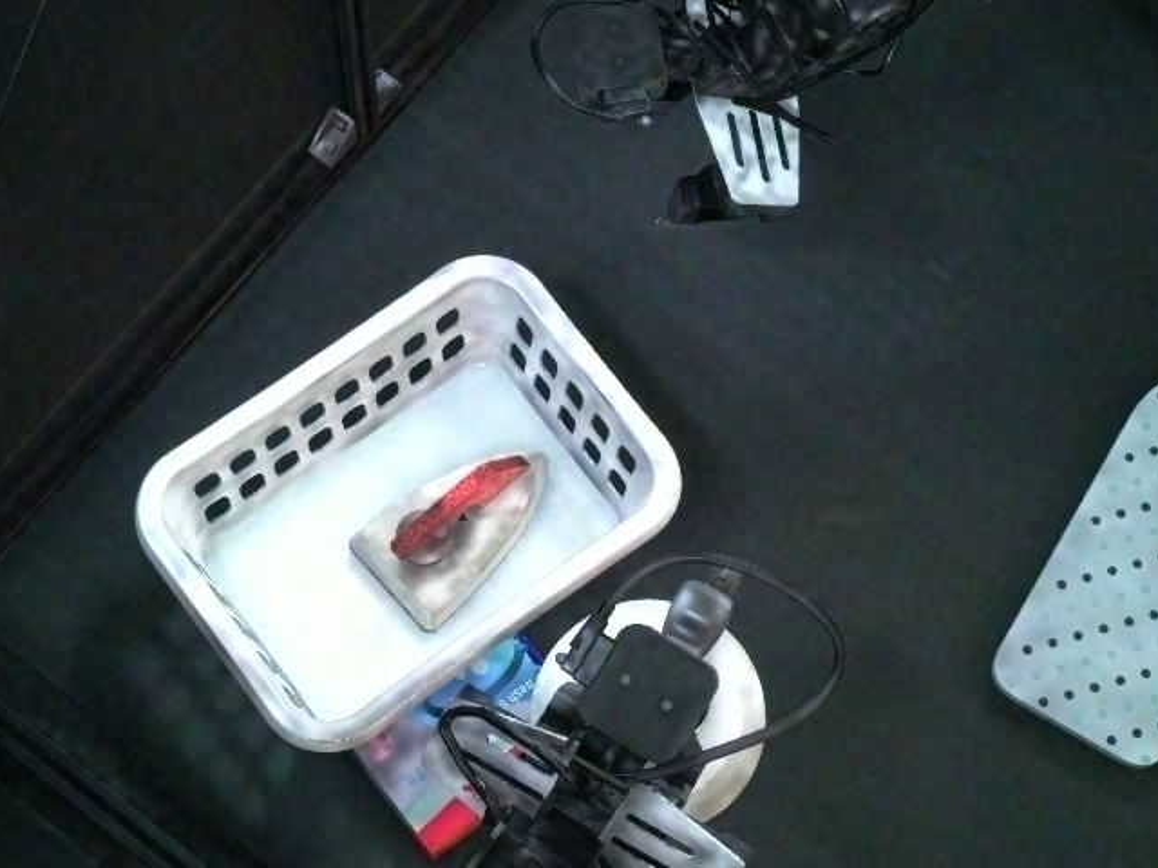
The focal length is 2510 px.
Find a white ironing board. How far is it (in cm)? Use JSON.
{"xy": [1120, 675], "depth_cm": 147.9}
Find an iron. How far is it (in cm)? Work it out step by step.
Pixel: (485, 494)
Edge pixels: (386, 591), (540, 451)
Size in pixels = √((540 - 386)² + (591 - 451)²) = 208 px
Real size ≈ 12.5 cm
Distance from the camera = focal length × real size / size in pixels = 2510 × 12.5 / 208 = 150.8 cm
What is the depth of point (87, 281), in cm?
143.1
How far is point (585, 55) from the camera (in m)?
1.334
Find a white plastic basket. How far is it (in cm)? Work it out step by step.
Pixel: (350, 637)
Edge pixels: (208, 639), (600, 358)
Size in pixels = √((600 - 208)² + (639 - 358)²) = 482 px
Real size ≈ 27.6 cm
Distance from the camera = focal length × real size / size in pixels = 2510 × 27.6 / 482 = 143.7 cm
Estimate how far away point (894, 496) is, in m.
1.543
